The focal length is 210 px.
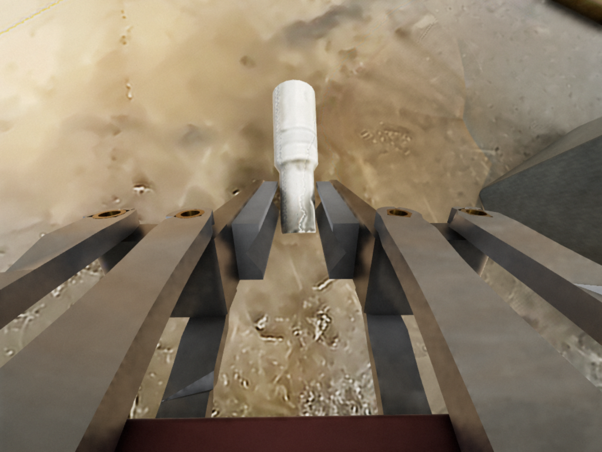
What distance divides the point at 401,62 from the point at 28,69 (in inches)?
12.02

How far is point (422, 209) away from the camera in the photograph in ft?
0.484

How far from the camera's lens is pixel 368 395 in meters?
0.135

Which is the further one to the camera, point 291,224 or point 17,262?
point 291,224

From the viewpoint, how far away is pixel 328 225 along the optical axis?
0.290 ft

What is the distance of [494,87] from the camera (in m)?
0.156

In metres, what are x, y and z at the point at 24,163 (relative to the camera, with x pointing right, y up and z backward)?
(-0.218, 0.049, -0.164)

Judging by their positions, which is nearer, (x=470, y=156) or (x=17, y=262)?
(x=17, y=262)

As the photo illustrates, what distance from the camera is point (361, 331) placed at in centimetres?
14.0

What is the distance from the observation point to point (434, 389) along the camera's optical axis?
0.134 meters

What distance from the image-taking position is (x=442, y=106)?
15.6 centimetres

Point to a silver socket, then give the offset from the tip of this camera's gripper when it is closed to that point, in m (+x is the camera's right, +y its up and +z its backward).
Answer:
(297, 174), offset (0.001, 0.009, 0.018)

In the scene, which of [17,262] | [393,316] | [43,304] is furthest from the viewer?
[43,304]

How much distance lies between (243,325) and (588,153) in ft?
0.659

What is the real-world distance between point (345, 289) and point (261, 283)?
0.059m

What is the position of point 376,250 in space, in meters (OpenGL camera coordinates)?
(0.017, -0.006, -0.048)

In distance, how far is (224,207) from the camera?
0.226ft

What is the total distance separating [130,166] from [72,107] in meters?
0.073
